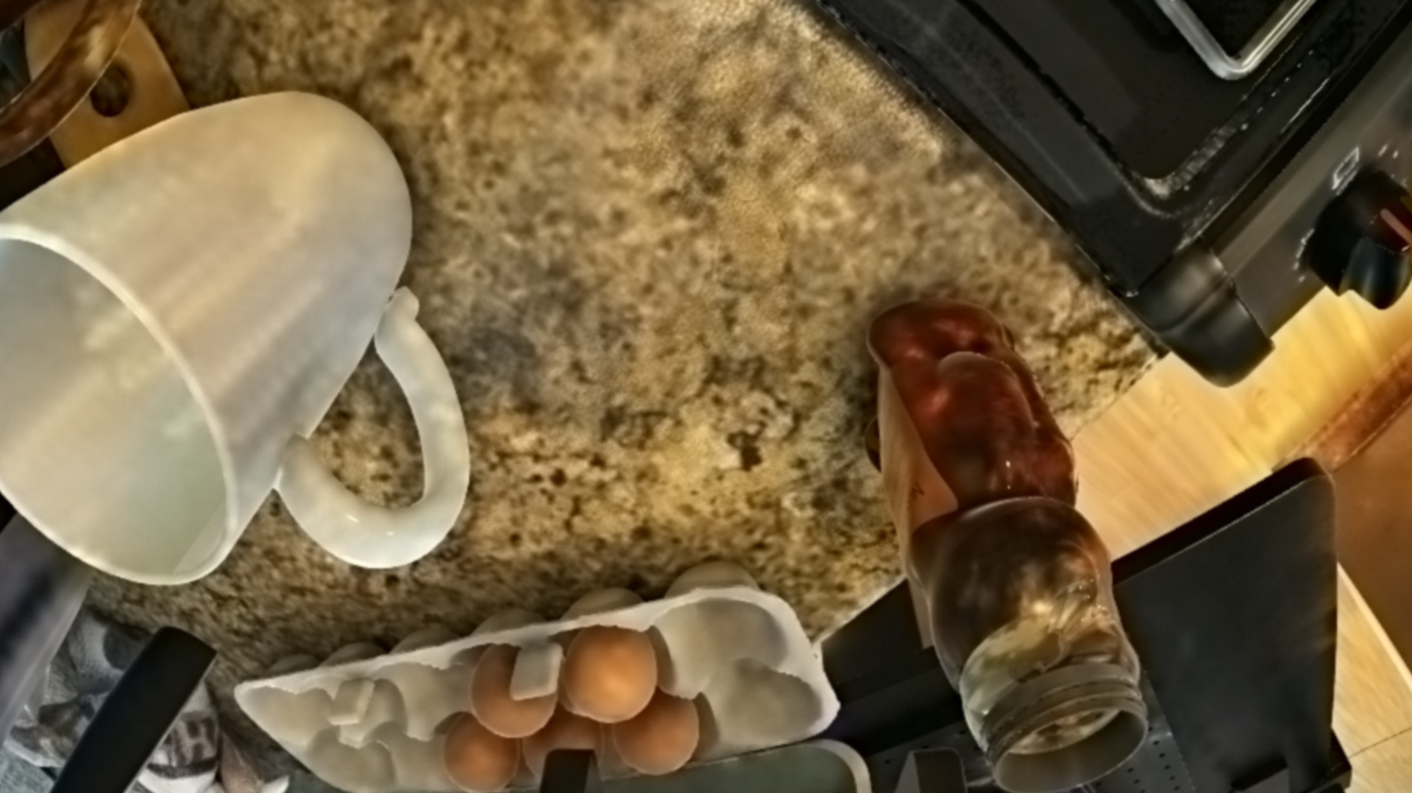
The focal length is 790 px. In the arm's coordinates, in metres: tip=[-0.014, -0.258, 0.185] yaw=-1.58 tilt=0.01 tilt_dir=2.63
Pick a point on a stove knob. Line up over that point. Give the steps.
Stove knob: pixel (1352, 259)
Going straight down, the gripper lands at: (739, 304)
Offset right in the picture ≈ 0.213 m
Offset up in the picture ≈ 0.033 m
Picture right, in the arm's axes = (cos(yaw), sin(yaw)) = (cos(-1.58), sin(-1.58)) = (-0.009, -1.000)
Picture up, in the arm's axes = (-sin(yaw), cos(yaw)) = (1.000, -0.009)
Move = offset right × picture right + offset up × picture up = 0.213 × (-0.009, -1.000) + 0.033 × (1.000, -0.009) = (0.031, -0.213) m
Goal = tip + move = (-0.014, -0.258) + (0.031, -0.213) = (0.017, -0.471) m
Length of the move = √(0.031² + (-0.213)²) = 0.215 m
Lined up before the move (within 0.02 m)? 0.215 ≥ 0.02, so no
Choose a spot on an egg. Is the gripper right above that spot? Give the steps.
Egg: pixel (614, 689)
Going straight down, the gripper lands at: (739, 304)
Offset right in the picture ≈ -0.044 m
Offset up in the picture ≈ -0.131 m
Picture right, in the arm's axes = (cos(yaw), sin(yaw)) = (cos(-1.58), sin(-1.58)) = (-0.009, -1.000)
Picture up, in the arm's axes = (-sin(yaw), cos(yaw)) = (1.000, -0.009)
Move = offset right × picture right + offset up × picture up = -0.044 × (-0.009, -1.000) + (-0.131) × (1.000, -0.009) = (-0.131, 0.045) m
Goal = tip + move = (-0.014, -0.258) + (-0.131, 0.045) = (-0.145, -0.213) m
Length of the move = √((-0.131)² + 0.045²) = 0.139 m
Lined up (within 0.02 m)? 0.139 ≥ 0.02, so no
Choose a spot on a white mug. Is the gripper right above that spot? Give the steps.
White mug: pixel (251, 248)
Going straight down, the gripper lands at: (739, 304)
Offset right in the picture ≈ -0.098 m
Offset up in the picture ≈ 0.059 m
Picture right, in the arm's axes = (cos(yaw), sin(yaw)) = (cos(-1.58), sin(-1.58)) = (-0.009, -1.000)
Picture up, in the arm's axes = (-sin(yaw), cos(yaw)) = (1.000, -0.009)
Move = offset right × picture right + offset up × picture up = -0.098 × (-0.009, -1.000) + 0.059 × (1.000, -0.009) = (0.060, 0.097) m
Goal = tip + move = (-0.014, -0.258) + (0.060, 0.097) = (0.046, -0.161) m
Length of the move = √(0.060² + 0.097²) = 0.114 m
Lined up (within 0.02 m)? 0.114 ≥ 0.02, so no
